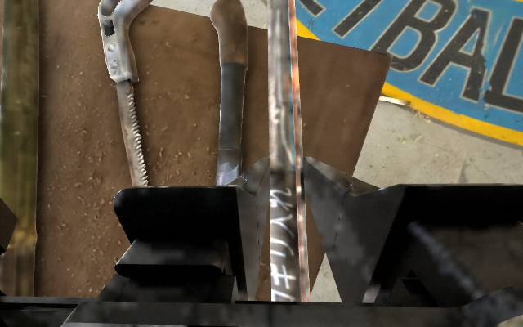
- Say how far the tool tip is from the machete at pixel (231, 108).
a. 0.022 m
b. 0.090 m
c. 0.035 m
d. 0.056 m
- b. 0.090 m
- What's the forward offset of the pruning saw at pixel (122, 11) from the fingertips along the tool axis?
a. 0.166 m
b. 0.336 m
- a. 0.166 m
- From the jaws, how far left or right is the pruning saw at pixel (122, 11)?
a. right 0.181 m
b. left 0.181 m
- b. left 0.181 m
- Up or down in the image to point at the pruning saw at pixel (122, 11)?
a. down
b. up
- b. up
